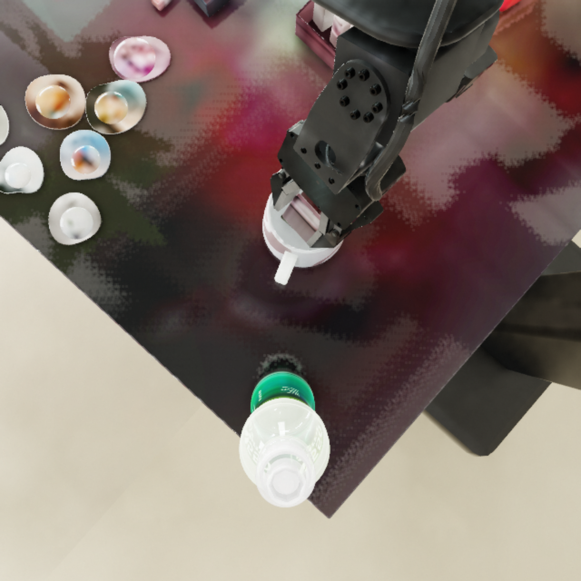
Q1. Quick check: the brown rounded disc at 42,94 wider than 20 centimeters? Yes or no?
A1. no

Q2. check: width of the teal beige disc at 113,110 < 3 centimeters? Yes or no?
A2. no

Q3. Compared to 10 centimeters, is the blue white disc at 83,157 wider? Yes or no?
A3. no

